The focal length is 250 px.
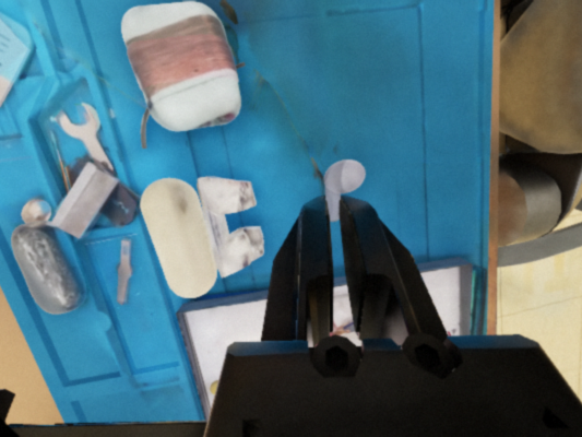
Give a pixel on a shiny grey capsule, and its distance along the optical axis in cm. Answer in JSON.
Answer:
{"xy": [56, 276], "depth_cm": 14.4}

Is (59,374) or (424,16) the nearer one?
(424,16)

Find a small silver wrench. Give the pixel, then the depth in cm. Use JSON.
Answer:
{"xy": [87, 121], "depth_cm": 14.1}

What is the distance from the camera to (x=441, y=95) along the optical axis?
139 mm

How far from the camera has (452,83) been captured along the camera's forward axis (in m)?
0.138

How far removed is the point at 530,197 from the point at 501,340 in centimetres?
27.2

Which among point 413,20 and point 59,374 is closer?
point 413,20

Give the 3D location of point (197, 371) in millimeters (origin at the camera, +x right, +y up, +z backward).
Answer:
(-59, -99, -169)

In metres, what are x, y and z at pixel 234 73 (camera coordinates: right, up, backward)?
(-0.026, 0.070, -0.124)

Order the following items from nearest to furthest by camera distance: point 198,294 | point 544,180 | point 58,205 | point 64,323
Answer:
point 198,294
point 58,205
point 64,323
point 544,180

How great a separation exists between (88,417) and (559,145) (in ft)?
1.306

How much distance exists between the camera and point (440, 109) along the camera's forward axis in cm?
14.1

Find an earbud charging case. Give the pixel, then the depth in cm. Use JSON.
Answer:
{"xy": [165, 60], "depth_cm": 11.5}

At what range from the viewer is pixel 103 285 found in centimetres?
16.2

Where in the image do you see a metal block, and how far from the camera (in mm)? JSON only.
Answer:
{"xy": [87, 199], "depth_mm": 142}

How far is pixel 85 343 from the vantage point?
0.172m

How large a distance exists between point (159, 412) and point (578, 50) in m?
0.379

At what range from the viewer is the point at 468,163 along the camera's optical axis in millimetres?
148

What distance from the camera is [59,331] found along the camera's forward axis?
0.558 feet

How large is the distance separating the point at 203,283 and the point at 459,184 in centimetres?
15.9

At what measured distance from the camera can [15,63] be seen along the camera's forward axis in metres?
0.135

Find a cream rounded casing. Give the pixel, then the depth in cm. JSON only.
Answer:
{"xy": [174, 219], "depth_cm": 10.9}

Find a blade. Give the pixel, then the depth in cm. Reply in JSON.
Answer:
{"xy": [126, 264], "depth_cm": 15.8}
